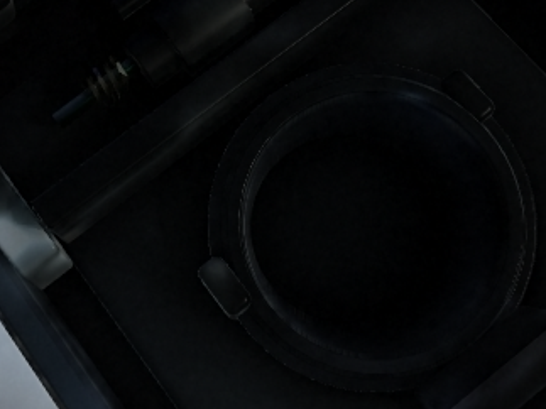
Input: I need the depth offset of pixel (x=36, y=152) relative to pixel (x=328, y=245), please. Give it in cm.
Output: -3.2 cm
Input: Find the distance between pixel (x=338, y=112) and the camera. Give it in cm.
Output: 18.5 cm
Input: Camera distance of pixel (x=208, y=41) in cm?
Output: 17.2 cm
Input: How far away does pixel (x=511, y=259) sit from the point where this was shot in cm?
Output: 17.1 cm
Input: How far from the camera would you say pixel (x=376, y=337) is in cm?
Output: 18.9 cm
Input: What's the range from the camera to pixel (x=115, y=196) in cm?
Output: 17.3 cm
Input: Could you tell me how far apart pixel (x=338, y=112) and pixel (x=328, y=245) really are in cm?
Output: 3.4 cm
